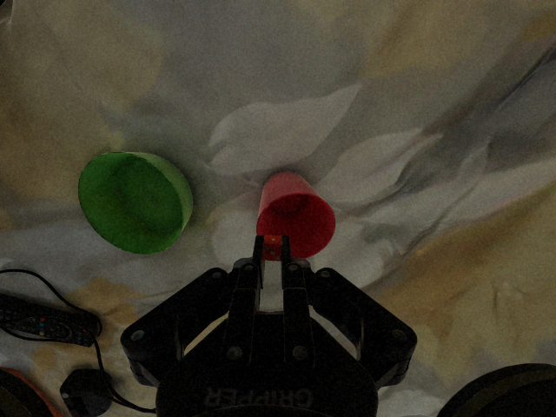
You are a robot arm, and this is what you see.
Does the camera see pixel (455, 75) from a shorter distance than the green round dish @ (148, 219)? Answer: Yes.
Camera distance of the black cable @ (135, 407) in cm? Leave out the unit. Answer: 32
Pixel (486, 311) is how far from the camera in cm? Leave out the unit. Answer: 40
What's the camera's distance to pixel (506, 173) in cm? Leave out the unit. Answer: 32
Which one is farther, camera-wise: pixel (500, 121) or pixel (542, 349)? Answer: pixel (542, 349)
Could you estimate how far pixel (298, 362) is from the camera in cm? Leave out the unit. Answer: 9
